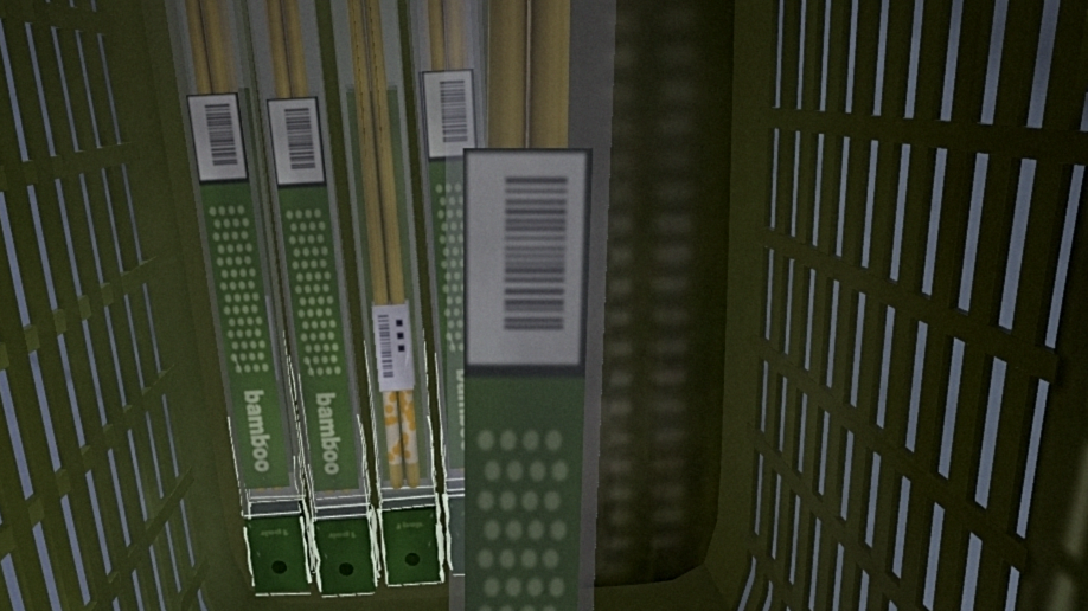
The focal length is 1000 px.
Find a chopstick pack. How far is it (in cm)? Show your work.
Location: (385, 190)
Opposite edges: (356, 263), (417, 258)
Apparent size = √((417 − 356)² + (263 − 258)²) = 61 px
True size ≈ 2.4 cm
Depth = focal length × true size / apparent size = 1000 × 2.4 / 61 = 39.3 cm
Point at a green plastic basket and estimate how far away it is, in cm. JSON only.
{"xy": [720, 180], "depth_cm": 40.3}
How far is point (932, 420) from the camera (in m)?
0.275
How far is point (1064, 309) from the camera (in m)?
0.220
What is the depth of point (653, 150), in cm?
39.8
